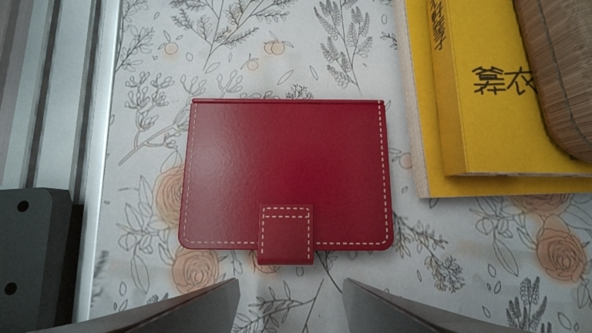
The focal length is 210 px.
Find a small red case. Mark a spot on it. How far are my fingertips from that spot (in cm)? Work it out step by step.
Where the fingertips would meet: pixel (291, 286), depth ≈ 9.5 cm
Small red case: pixel (287, 163), depth ≈ 10.6 cm
Forward = object depth − fingertip depth = 10.6 − 9.5 = 1.1 cm
Right of the fingertips ≈ -0.2 cm
Down from the fingertips ≈ -5.7 cm
Distance = √(forward² + right² + down²) = √(1.1² + (-0.2)² + (-5.7)²) = 5.8 cm
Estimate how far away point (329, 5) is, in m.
0.141
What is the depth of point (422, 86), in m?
0.117
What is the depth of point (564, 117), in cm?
8.6
